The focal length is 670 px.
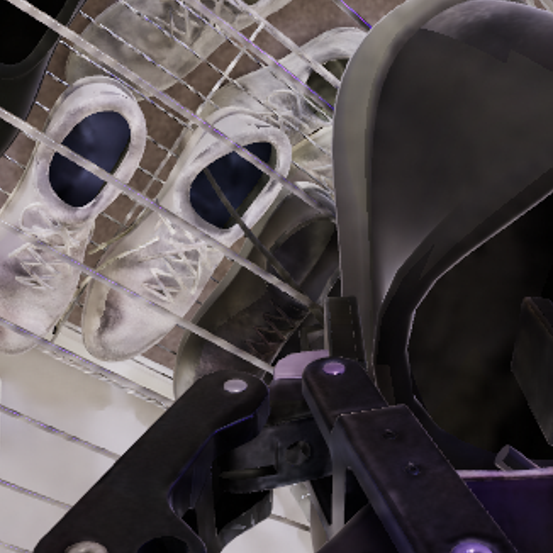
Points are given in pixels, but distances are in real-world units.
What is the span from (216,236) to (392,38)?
402mm

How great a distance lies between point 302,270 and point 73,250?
0.247m

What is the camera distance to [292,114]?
74.8cm

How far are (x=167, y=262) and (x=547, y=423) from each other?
488 mm

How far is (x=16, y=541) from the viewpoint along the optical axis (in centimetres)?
43.1

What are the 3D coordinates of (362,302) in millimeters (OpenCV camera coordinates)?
(30, 9, 231)

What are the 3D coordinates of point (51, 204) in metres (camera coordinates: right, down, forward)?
(-0.184, -0.061, 0.528)

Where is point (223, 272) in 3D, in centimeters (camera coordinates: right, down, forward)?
(-7.0, -0.6, 88.0)

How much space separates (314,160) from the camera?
804 millimetres

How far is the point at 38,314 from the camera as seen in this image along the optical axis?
0.594 m

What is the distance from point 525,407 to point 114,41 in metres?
0.571

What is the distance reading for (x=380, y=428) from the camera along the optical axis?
97mm

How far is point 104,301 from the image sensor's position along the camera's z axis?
2.050ft

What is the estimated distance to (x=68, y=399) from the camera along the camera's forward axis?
0.676 meters

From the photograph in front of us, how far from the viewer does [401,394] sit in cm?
18.2

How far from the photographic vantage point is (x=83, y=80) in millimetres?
568
